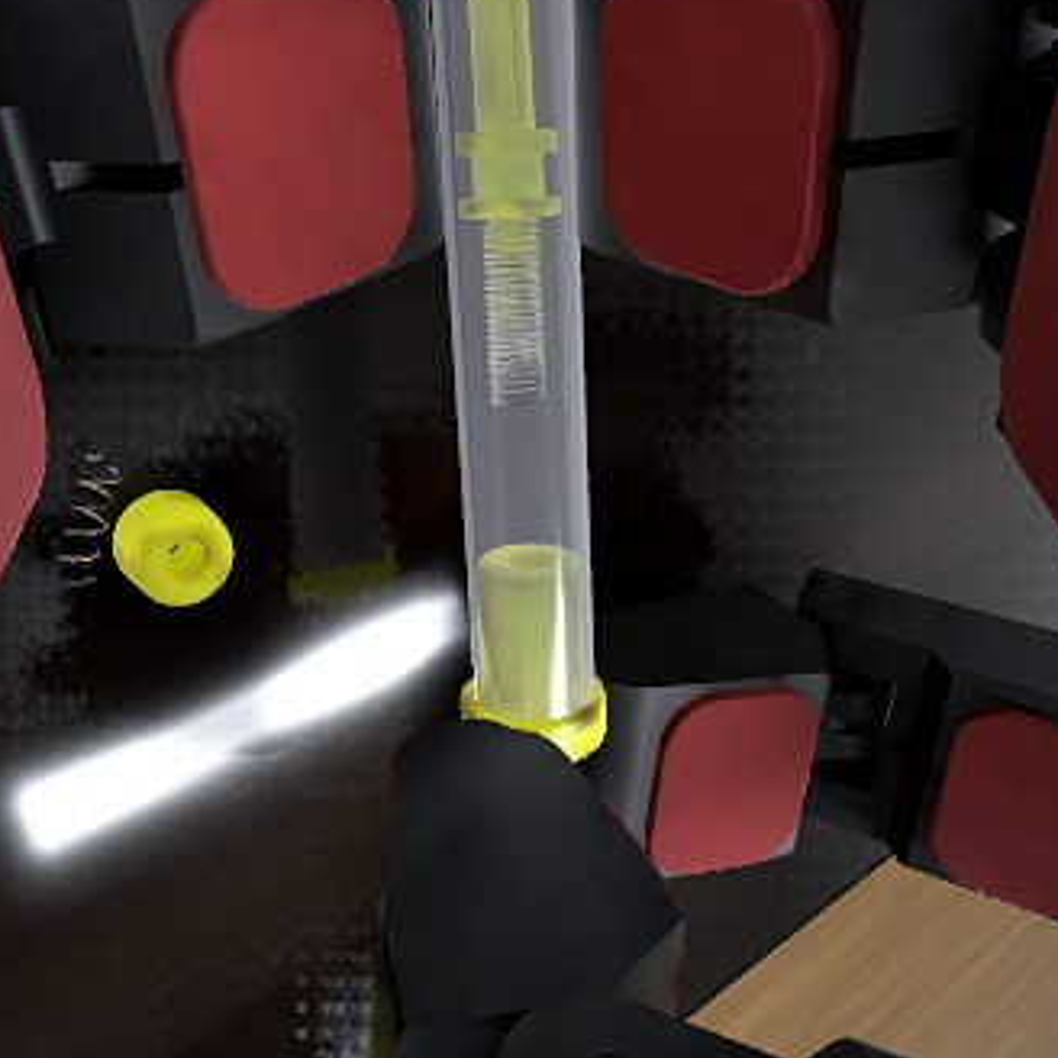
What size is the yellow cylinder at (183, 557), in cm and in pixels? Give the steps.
Real size ≈ 1.8 cm
Edge pixels: (132, 506), (216, 590)
Size in the image = √((216 - 132)² + (590 - 506)²) = 119 px
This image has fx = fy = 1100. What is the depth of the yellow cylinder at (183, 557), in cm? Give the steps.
Distance from the camera = focal length · real size / size in the image = 1100 · 1.8 / 119 = 16.6 cm
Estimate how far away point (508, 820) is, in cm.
13.9
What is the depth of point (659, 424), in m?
0.222
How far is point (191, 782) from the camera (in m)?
0.182
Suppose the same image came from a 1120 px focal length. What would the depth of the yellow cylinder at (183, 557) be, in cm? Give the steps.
Distance from the camera = focal length · real size / size in the image = 1120 · 1.8 / 119 = 16.9 cm
